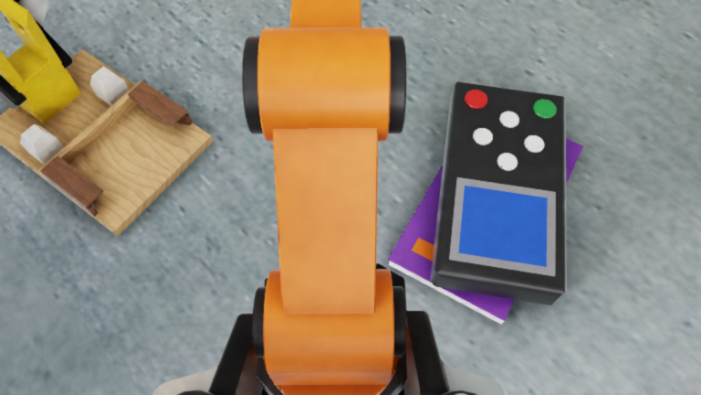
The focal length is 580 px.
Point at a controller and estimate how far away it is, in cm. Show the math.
Location: (487, 125)
Opposite edges: (441, 186), (565, 200)
Size in the image = sqrt((565 - 441)^2 + (200 - 186)^2) = 125 px
True size: about 6.0 cm
Depth = focal length * true size / size in the image = 580 * 6.0 / 125 = 27.8 cm
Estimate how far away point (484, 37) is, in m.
0.36
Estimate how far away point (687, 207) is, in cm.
31.0
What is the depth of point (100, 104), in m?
0.33
